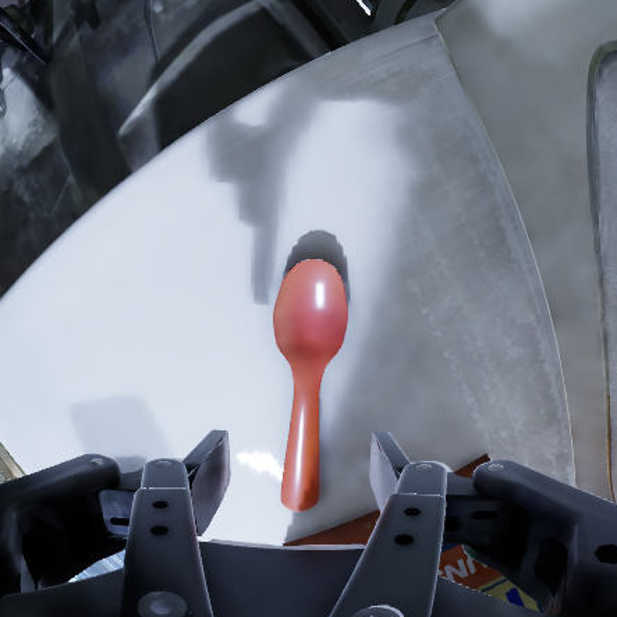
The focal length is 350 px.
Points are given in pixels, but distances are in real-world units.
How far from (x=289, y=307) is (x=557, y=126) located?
0.14 m

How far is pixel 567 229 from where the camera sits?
128mm

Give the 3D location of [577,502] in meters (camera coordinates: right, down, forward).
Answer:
(0.054, 0.041, 0.049)

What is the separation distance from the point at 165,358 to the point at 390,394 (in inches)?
4.70

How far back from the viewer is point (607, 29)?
6.0 cm

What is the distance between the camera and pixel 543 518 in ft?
0.17

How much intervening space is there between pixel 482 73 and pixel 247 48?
3.457ft

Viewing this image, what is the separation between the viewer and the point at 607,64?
6.8cm

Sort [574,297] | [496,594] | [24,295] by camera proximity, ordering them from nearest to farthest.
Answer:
[496,594], [574,297], [24,295]

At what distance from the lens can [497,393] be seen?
0.18 meters

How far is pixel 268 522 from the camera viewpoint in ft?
0.68

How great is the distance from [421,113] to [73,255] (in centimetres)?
18.8

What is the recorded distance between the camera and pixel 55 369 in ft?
0.58

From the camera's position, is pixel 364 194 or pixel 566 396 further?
pixel 566 396

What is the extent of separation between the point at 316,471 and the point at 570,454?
0.19 meters

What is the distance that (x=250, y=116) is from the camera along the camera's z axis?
13.6 cm

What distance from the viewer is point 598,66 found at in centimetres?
7.2

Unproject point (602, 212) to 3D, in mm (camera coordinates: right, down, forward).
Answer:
(123, -38, 106)

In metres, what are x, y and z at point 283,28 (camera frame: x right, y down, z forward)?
(-0.081, -0.864, 0.841)

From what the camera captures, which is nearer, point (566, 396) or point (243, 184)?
point (243, 184)

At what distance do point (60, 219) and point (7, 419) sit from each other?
44.44 inches

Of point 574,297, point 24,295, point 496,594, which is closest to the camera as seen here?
point 496,594
